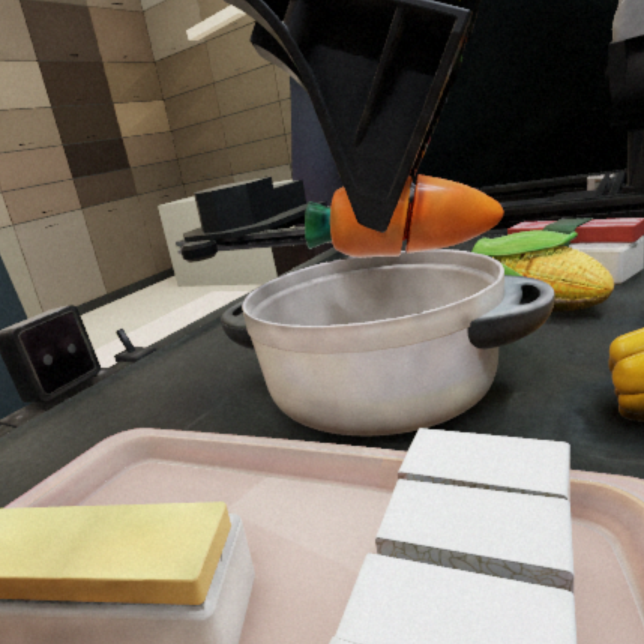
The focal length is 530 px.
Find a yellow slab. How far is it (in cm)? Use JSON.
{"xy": [53, 548], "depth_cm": 13.7}
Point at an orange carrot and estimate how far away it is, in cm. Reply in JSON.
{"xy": [331, 222], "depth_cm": 23.0}
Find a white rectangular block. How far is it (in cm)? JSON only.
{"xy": [449, 605], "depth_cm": 9.3}
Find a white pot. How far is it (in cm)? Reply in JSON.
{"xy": [400, 377], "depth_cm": 19.8}
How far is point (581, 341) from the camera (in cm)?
26.5
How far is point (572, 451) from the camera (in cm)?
18.6
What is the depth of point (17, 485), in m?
0.24
